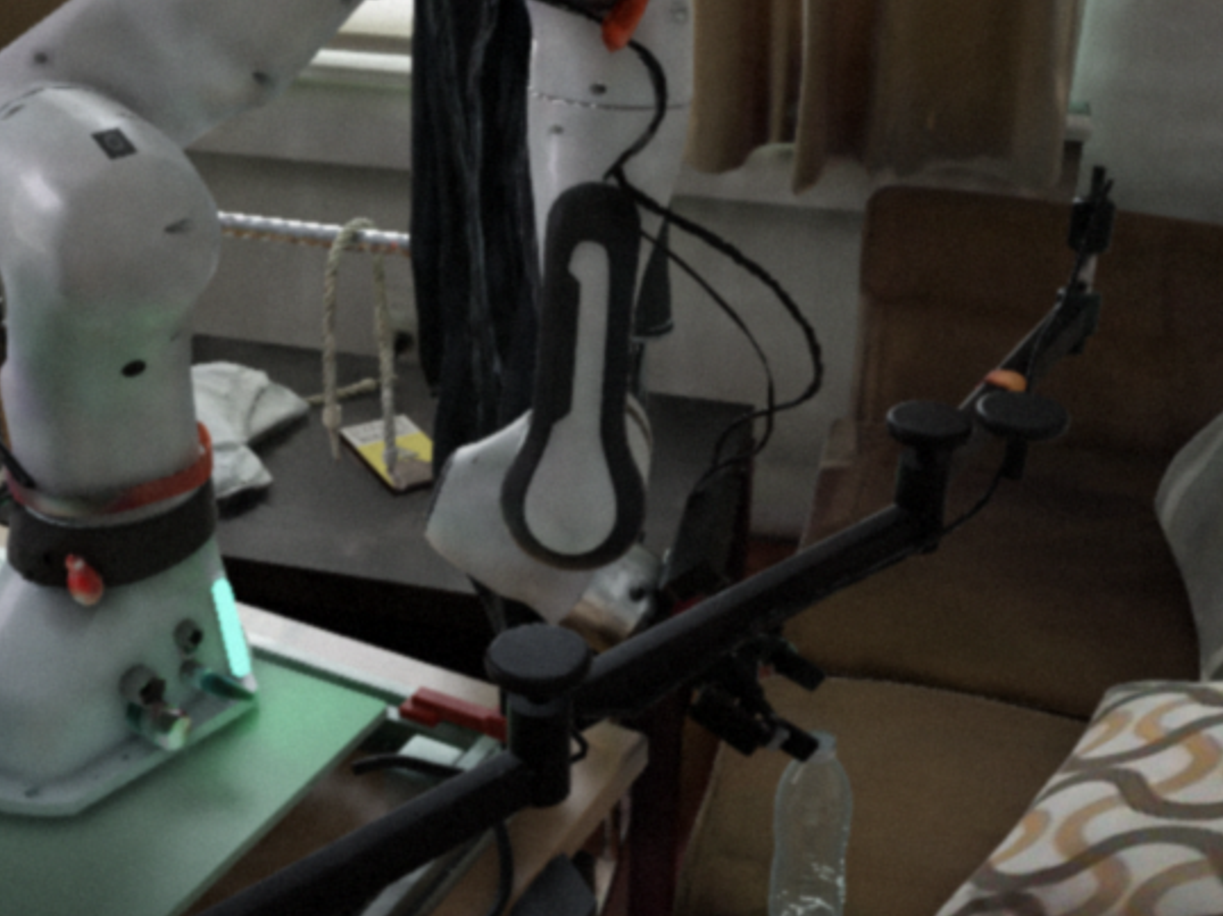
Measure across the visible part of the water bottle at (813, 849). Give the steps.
Actual size ~ 5.7 cm
Edge pixels: (775, 846), (845, 852)
Apparent size = sqrt((845 - 775)**2 + (852 - 846)**2) = 70 px
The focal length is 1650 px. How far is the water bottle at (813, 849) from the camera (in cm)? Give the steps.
Distance from the camera = focal length * actual size / apparent size = 1650 * 5.7 / 70 = 134.4 cm
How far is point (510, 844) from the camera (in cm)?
101.2
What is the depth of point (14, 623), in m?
0.987
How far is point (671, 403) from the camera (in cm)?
225.5
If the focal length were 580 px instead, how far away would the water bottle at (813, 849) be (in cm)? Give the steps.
Distance from the camera = focal length * actual size / apparent size = 580 * 5.7 / 70 = 47.2 cm
